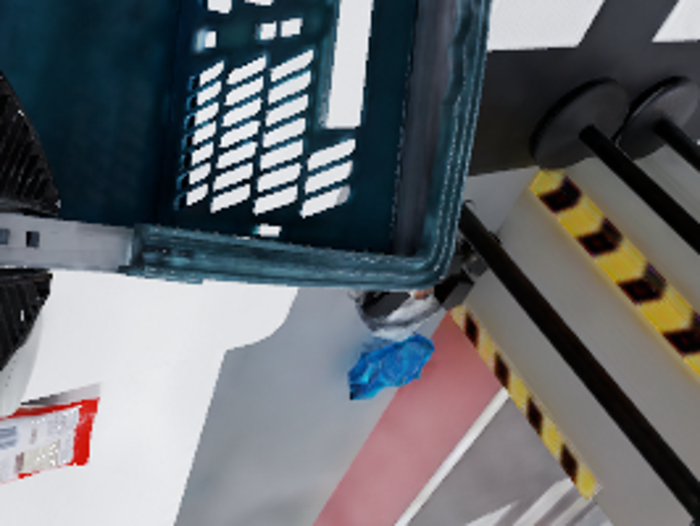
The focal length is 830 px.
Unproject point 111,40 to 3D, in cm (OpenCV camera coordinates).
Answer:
(-10.5, -9.8, 35.4)

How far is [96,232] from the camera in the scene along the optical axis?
0.619 ft

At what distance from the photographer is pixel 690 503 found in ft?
4.958

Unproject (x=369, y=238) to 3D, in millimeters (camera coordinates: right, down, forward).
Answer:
(6, -9, 293)

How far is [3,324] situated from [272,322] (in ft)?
2.630

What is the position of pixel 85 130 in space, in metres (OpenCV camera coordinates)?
(-0.114, -0.057, 0.348)

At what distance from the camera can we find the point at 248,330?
3.132 ft

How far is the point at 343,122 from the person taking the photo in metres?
0.761

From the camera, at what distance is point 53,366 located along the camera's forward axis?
0.814 m

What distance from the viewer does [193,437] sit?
3.905 feet

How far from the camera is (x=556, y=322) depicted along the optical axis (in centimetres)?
170.7

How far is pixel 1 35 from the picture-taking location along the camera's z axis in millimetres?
317

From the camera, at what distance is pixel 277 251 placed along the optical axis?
0.747 feet
